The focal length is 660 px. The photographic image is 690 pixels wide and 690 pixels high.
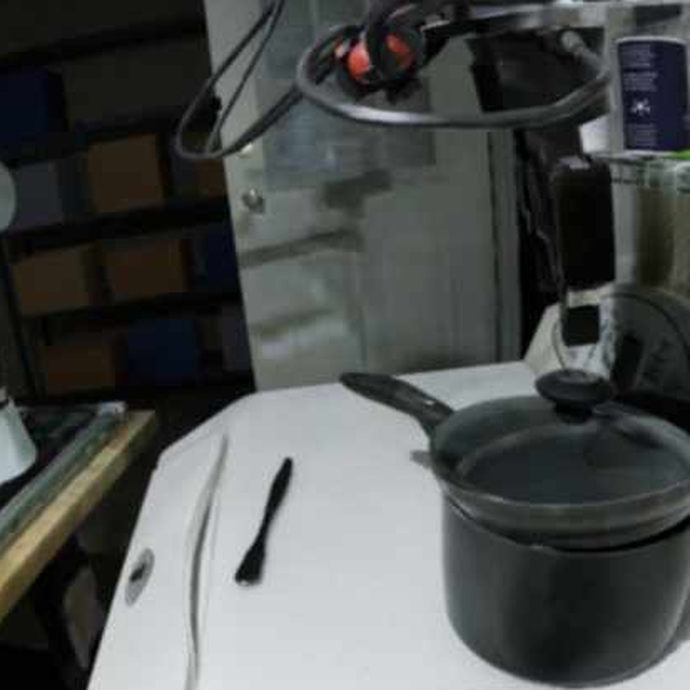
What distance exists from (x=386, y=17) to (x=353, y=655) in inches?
15.84

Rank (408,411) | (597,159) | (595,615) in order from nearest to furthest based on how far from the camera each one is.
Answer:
(595,615) < (408,411) < (597,159)

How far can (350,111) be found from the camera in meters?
0.188

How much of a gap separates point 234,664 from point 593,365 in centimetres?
55.3

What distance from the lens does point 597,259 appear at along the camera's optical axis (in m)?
0.294

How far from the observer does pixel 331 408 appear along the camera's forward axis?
865mm

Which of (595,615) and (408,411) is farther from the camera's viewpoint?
(408,411)

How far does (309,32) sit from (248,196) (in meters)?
0.526

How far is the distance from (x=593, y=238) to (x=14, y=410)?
27.89 inches

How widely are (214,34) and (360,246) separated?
78.5 cm

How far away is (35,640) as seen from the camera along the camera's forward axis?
5.523ft

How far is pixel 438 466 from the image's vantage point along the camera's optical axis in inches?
15.54

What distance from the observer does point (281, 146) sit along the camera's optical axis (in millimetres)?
1907

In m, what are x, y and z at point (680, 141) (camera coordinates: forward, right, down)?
(0.657, 0.376, -0.234)

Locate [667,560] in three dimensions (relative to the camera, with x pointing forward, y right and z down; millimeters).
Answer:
(343, 191, 123)

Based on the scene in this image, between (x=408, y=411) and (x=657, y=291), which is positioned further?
(x=657, y=291)

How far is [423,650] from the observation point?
17.08 inches

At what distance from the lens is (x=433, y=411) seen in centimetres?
51.1

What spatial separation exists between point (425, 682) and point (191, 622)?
0.231 metres

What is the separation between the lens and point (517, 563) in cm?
35.8

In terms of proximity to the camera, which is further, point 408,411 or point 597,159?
point 597,159

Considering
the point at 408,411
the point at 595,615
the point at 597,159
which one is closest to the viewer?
the point at 595,615

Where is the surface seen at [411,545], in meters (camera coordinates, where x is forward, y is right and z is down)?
(0.561, 0.060, 0.175)
